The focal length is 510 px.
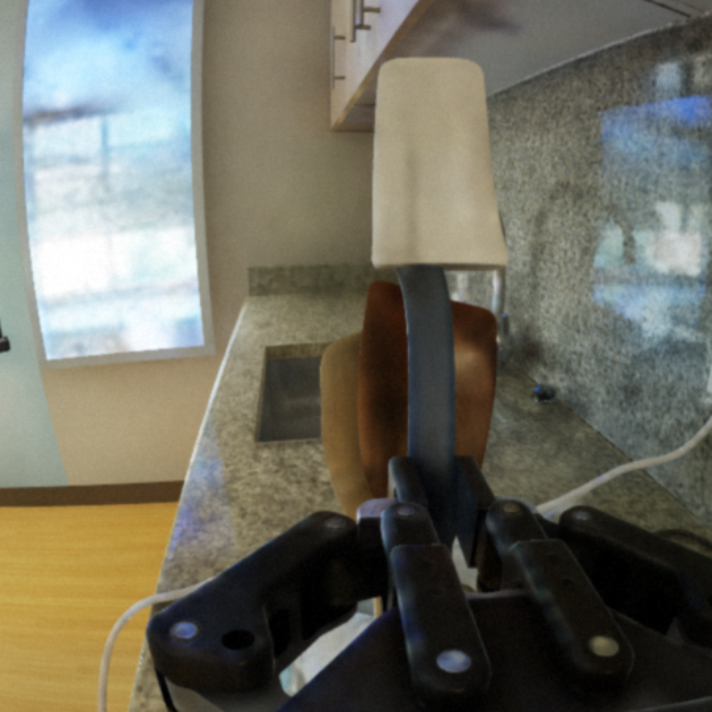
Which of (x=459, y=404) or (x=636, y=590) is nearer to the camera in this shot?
(x=636, y=590)

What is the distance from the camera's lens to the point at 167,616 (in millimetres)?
78

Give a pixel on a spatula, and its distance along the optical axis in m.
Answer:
[440, 180], 0.177 m

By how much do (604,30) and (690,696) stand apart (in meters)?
0.749

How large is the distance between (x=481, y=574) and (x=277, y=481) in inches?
20.66

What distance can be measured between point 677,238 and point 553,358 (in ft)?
1.241

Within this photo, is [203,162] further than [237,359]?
Yes

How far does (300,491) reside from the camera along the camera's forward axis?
0.598 metres

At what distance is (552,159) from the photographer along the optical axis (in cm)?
81.0

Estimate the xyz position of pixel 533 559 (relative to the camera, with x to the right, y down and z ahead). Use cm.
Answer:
(3.6, 4.1, 9.2)

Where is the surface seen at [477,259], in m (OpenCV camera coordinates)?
(0.041, -0.034, 0.170)

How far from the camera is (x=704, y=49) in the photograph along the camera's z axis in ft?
1.350

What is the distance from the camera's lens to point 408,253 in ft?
0.560

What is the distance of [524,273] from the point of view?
3.167 feet

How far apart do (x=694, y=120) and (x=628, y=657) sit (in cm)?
62.0

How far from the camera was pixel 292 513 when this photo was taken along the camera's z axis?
55.3 cm

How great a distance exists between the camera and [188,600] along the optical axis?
8.3cm

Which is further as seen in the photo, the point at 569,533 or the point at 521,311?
the point at 521,311
